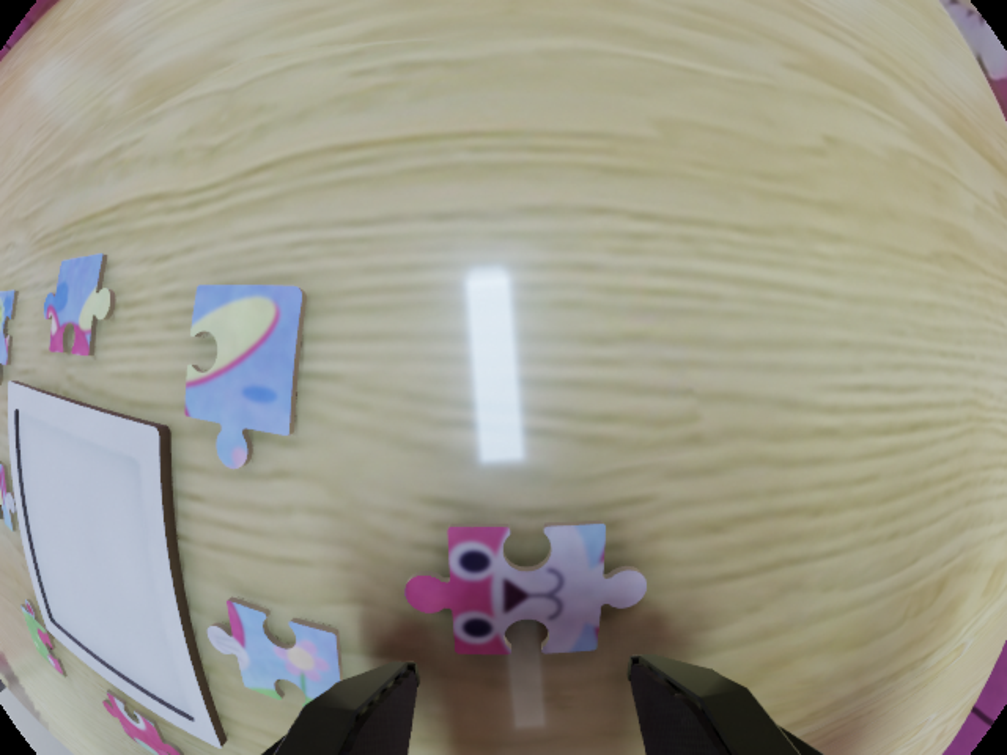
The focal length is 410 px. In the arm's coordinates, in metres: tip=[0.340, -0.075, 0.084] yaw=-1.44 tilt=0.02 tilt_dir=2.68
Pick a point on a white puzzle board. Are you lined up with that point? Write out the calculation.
White puzzle board: at (104, 537)
Going straight down, the gripper lands at: (518, 634)
Offset right in the image ≈ -0.122 m
Offset up in the image ≈ 0.007 m
Image right, in the arm's axes = (cos(yaw), sin(yaw)) = (cos(-1.44), sin(-1.44)) = (0.130, -0.991)
Image up, in the arm's axes = (-sin(yaw), cos(yaw)) = (0.991, 0.130)
Move = offset right · image right + offset up · image up = -0.122 · (0.130, -0.991) + 0.007 · (0.991, 0.130) = (-0.009, 0.122) m
New position = tip + move = (0.340, -0.075) + (-0.009, 0.122) = (0.331, 0.047) m
Distance to move = √((-0.009)² + 0.122²) = 0.122 m
Lined up (within 0.02 m)? 0.122 ≥ 0.02, so no
